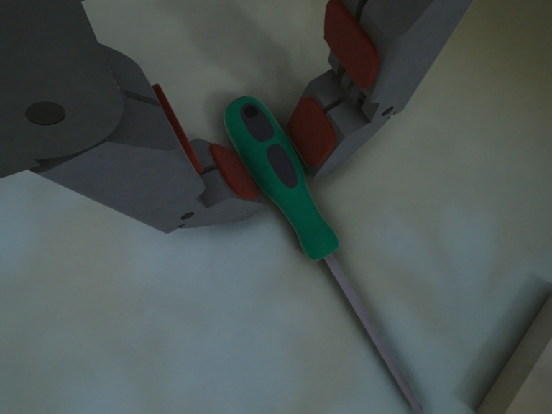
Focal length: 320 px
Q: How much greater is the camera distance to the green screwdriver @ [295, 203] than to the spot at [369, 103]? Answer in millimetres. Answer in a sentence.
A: Depth difference is 36 mm.
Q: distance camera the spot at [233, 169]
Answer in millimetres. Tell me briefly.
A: 157 mm.
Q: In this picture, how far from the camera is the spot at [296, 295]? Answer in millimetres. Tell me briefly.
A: About 182 mm from the camera.
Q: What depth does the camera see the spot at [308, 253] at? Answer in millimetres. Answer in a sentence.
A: The depth is 171 mm.
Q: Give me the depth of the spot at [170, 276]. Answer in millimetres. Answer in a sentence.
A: The spot at [170, 276] sits about 185 mm away.
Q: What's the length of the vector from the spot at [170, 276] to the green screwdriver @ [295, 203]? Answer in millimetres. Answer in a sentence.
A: It's about 85 mm.
